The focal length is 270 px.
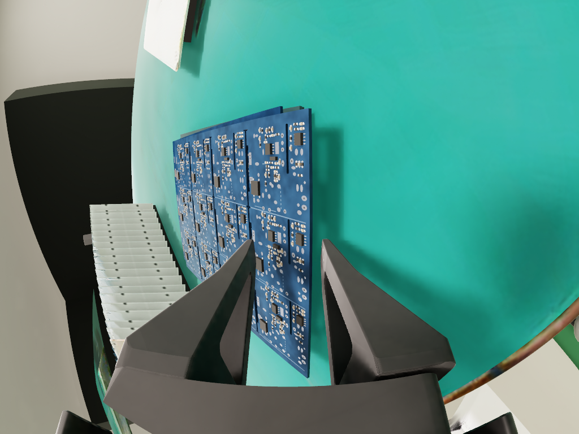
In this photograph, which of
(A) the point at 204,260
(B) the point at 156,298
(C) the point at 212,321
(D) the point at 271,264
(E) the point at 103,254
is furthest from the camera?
(E) the point at 103,254

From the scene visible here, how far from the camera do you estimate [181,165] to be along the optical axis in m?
0.240

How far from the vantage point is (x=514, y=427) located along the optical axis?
0.030 meters

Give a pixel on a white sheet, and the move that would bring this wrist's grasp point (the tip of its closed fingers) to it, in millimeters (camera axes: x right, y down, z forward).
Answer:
(177, 22), offset (-114, -214, 88)

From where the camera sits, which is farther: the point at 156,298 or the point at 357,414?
the point at 156,298

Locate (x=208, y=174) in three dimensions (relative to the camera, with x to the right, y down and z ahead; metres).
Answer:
(-0.058, -0.031, 0.187)

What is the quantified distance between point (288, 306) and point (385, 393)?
0.309ft

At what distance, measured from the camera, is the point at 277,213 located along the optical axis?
12.7cm

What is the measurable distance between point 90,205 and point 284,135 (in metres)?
0.414

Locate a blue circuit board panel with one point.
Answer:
(208, 199)

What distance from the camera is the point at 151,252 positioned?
0.342 metres

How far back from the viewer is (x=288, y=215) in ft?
0.397

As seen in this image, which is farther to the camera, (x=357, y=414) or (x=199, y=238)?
(x=199, y=238)

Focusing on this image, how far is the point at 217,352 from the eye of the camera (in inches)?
2.52

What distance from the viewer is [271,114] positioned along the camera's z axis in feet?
0.410

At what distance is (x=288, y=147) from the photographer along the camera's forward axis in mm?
115

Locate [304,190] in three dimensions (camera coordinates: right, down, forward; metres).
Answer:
(0.006, -0.011, 0.110)

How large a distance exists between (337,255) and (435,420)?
0.070m

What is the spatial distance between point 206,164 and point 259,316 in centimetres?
11.2
